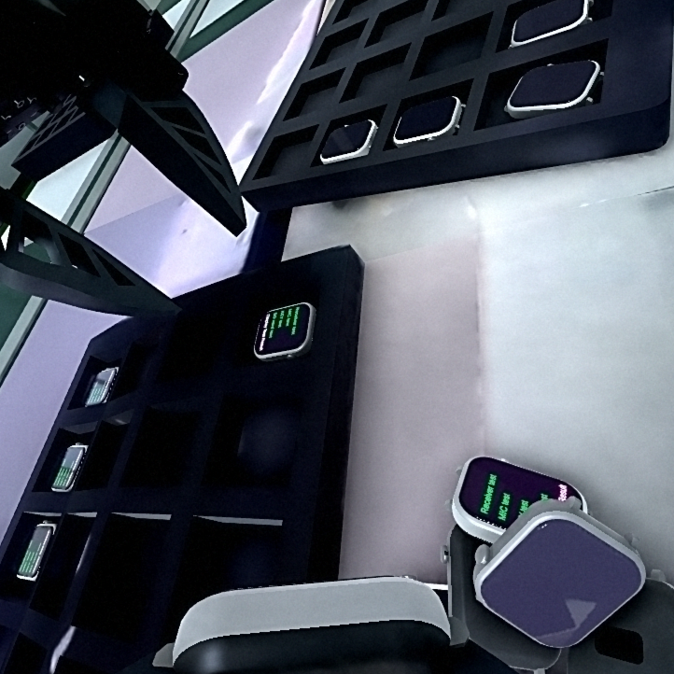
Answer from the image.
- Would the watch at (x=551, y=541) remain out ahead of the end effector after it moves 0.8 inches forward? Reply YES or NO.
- YES.
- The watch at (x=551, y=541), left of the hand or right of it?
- Right.
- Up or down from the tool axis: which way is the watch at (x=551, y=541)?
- Down.
